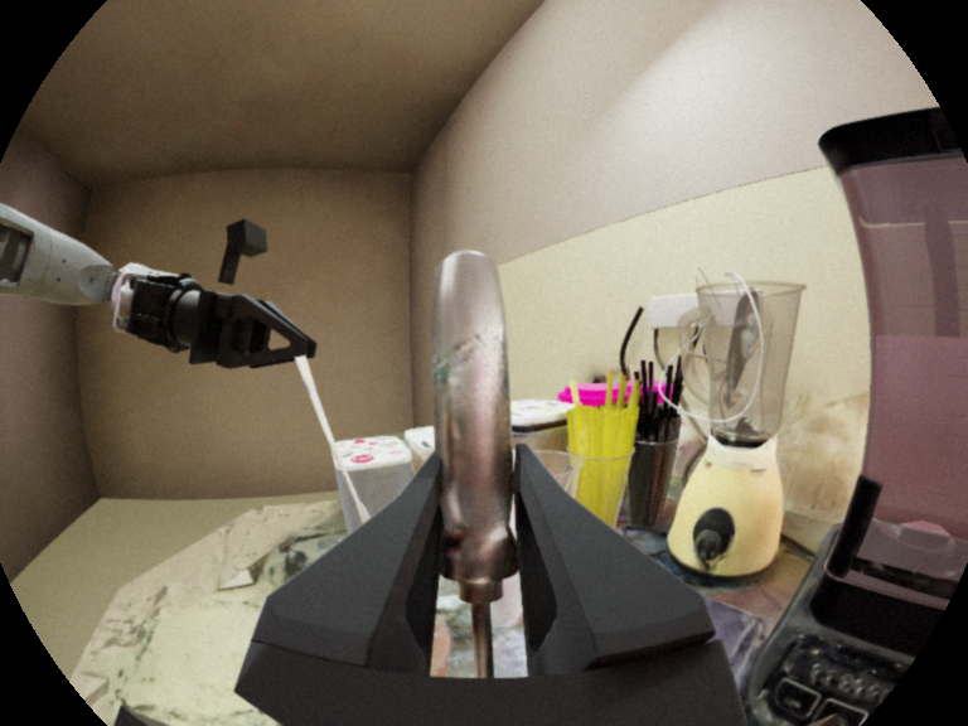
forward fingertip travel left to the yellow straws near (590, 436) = 259 millimetres
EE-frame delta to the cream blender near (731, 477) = right: 304 millimetres; down: 211 millimetres; forward: 157 millimetres
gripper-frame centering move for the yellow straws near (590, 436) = right: 139 millimetres; down: 217 millimetres
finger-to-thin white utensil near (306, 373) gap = 245 millimetres
